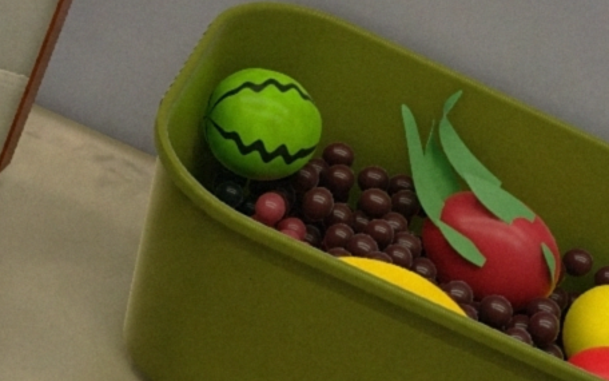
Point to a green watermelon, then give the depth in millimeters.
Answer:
(239,126), 935 millimeters

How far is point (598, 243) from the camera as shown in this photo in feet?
3.388

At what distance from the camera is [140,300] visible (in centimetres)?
87.9

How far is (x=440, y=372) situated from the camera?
82.3 centimetres

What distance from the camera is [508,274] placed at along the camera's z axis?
0.952 meters

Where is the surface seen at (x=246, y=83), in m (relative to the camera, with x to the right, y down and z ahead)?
(-0.037, -0.069, 0.946)

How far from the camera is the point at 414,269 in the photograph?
0.954 metres

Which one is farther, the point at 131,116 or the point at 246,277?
the point at 131,116

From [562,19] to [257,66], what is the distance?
0.692ft

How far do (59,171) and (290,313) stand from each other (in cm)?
28.1

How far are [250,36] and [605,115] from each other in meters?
0.255

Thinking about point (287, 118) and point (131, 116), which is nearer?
point (287, 118)

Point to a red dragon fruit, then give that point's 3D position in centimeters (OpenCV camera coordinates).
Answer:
(501,246), at (12.9, 3.7, 95.0)

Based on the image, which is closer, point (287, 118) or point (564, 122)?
point (287, 118)

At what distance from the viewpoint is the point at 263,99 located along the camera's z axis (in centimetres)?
93.7

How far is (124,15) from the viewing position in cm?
105.6

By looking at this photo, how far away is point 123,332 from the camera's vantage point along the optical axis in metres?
0.918

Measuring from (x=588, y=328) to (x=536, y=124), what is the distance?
147mm

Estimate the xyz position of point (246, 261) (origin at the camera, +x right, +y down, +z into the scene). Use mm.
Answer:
(-32, 39, 811)
